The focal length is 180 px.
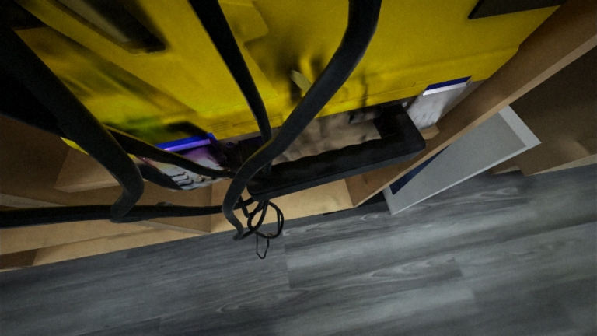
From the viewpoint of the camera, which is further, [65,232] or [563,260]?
[563,260]

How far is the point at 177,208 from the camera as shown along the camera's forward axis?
95 mm

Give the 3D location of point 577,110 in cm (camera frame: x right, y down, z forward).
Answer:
(102.2, -21.0, 64.7)

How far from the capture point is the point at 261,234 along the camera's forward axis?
0.849 ft

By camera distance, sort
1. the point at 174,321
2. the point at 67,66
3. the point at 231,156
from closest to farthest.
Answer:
1. the point at 67,66
2. the point at 231,156
3. the point at 174,321

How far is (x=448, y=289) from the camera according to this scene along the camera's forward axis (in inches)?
28.61

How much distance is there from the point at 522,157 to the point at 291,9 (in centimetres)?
126.1

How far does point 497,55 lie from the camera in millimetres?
169

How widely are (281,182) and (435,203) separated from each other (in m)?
1.020

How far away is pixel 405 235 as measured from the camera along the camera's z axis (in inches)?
31.96

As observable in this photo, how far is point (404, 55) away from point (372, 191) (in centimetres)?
45.3

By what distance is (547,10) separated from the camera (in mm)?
143

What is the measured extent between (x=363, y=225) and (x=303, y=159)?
0.782m

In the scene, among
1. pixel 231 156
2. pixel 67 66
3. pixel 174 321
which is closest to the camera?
pixel 67 66

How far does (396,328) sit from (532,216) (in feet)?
2.854

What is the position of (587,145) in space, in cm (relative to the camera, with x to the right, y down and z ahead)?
(104.3, -8.3, 63.7)

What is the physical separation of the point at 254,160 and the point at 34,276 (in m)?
1.324

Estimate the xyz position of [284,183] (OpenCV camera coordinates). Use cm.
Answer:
(-1.2, 1.3, 15.0)

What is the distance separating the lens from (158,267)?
74.1 centimetres

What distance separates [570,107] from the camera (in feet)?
2.170

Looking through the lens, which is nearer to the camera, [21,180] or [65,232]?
[21,180]

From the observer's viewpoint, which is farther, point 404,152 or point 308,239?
point 308,239

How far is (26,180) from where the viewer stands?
8.36 inches
